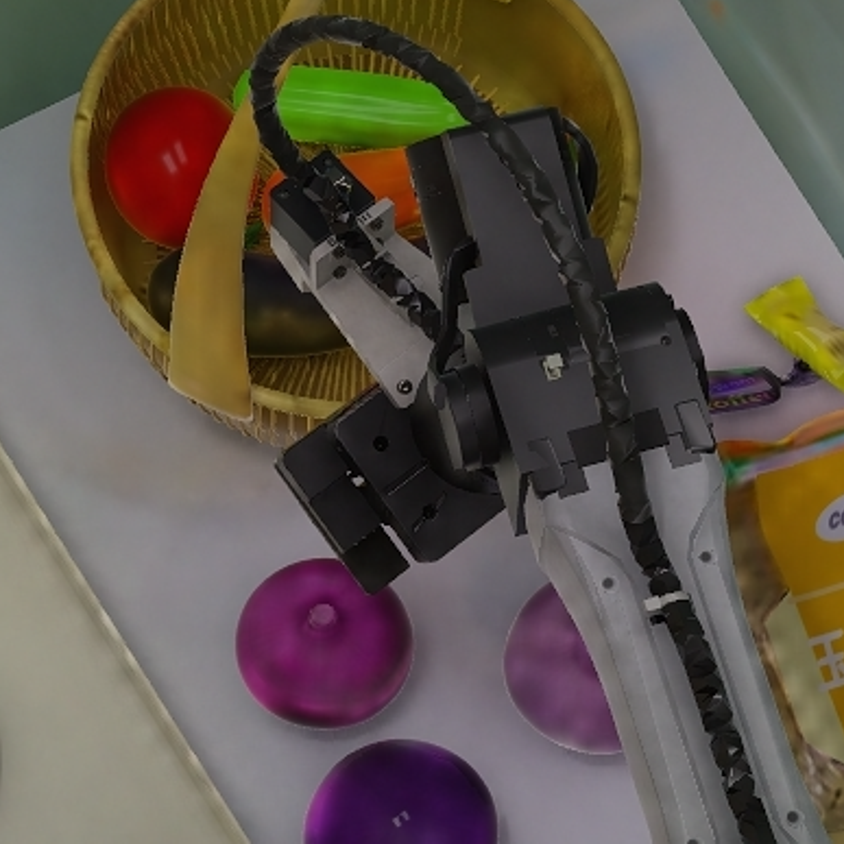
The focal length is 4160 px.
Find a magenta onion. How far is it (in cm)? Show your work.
Location: (306, 613)
Edge pixels: (244, 606), (403, 686)
Apparent size = √((403 - 244)² + (686 - 606)²) = 178 px
Physical size ≈ 7.6 cm
Distance from the camera = focal length × physical size / apparent size = 4160 × 7.6 / 178 = 177.6 cm
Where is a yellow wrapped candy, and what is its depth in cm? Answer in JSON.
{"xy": [825, 339], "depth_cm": 186.1}
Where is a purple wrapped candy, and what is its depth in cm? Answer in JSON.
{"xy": [722, 389], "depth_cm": 185.3}
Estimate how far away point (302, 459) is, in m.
1.54
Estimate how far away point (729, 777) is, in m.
1.30
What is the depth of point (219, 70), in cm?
191.6
